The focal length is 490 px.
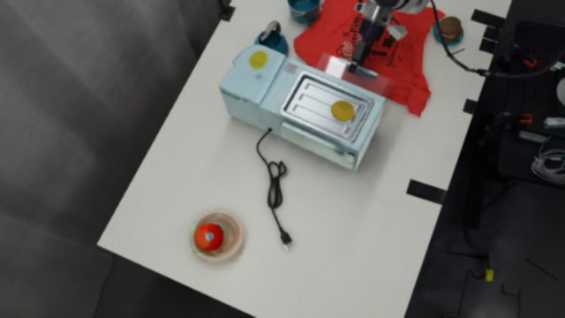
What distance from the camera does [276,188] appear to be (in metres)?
1.509

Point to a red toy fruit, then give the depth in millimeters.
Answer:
[207,239], 1405 millimeters

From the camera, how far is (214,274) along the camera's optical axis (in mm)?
1444

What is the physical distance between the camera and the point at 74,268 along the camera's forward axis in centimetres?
194.3

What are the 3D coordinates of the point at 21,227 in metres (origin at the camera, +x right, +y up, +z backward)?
(-0.827, -0.217, -1.563)

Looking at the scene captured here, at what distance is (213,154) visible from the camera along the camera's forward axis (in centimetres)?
157.7

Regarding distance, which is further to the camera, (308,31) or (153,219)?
(308,31)

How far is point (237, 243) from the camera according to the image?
4.691ft

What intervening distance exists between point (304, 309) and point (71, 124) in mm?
949

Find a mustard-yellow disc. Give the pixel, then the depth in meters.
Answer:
[347,109], 1.380 meters

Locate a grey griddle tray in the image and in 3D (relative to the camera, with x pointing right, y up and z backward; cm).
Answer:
(302, 104), at (5.6, 15.4, -139.9)

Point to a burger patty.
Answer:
[449, 24]

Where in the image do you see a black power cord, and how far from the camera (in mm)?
(286, 238), 1451 mm

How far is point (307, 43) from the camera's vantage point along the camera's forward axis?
5.551 feet

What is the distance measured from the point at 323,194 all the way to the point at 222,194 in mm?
311

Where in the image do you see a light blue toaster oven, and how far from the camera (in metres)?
[258, 77], 1.423 metres

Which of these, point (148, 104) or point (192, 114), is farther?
point (148, 104)

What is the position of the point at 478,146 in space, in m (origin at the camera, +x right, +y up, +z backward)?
(0.901, 0.059, -2.271)

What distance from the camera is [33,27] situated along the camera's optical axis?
126.2 cm

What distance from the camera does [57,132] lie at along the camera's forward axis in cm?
155.2

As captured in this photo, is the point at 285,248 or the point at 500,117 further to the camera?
the point at 500,117

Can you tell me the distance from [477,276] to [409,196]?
90.6 cm

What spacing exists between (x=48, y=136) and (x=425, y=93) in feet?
3.907
